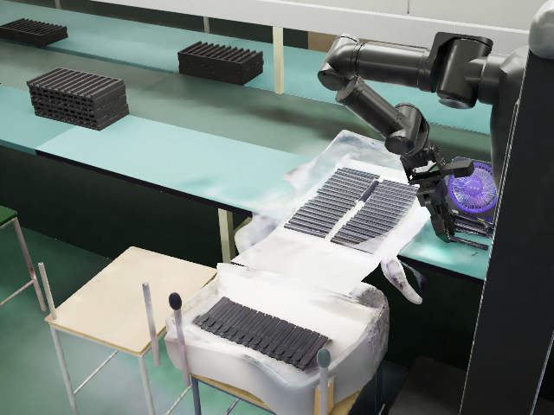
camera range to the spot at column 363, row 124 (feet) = 7.9
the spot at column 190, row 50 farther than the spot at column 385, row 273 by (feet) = 3.8
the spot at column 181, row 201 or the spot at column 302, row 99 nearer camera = spot at column 302, row 99
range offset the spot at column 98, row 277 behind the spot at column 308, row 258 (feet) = 0.9
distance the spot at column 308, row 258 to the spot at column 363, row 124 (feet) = 2.7
